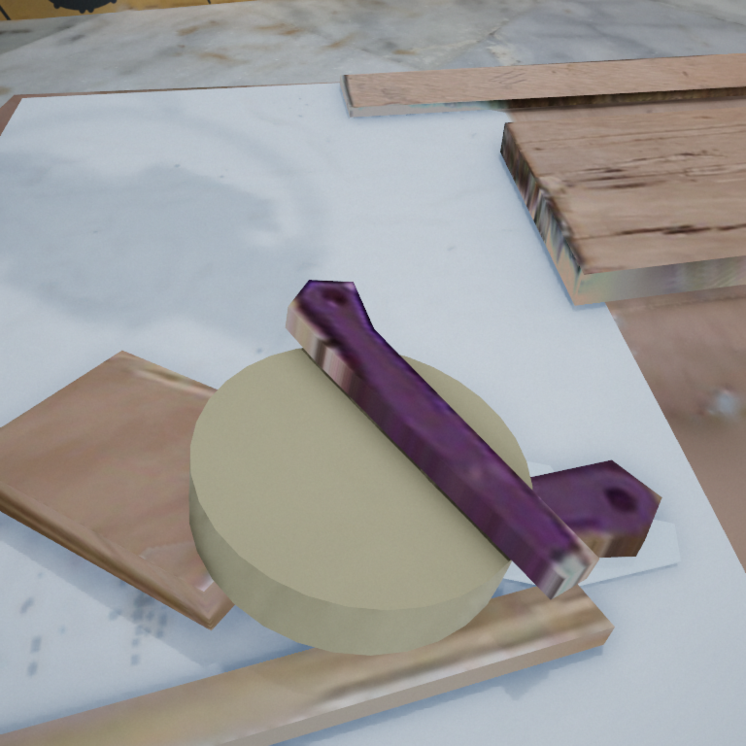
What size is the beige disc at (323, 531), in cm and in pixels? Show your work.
Physical size ≈ 9.1 cm
Opposite edges: (203, 409), (432, 642)
Apparent size = √((432 - 203)² + (642 - 409)²) = 327 px
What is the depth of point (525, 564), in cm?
18.4
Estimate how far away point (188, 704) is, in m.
0.192
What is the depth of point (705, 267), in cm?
32.0
